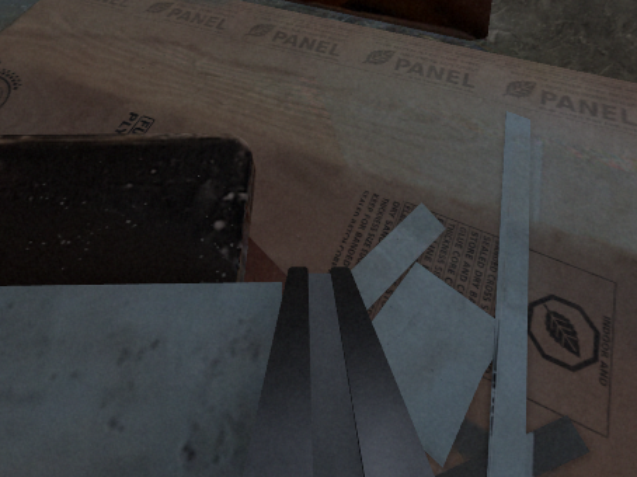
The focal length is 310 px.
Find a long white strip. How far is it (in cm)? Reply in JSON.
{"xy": [514, 404], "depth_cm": 48.5}
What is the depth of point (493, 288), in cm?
56.9
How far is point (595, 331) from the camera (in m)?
0.531
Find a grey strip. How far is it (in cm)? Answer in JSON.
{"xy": [559, 442], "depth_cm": 46.3}
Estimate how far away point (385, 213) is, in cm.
64.4
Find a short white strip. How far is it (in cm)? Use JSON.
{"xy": [383, 257], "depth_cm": 60.0}
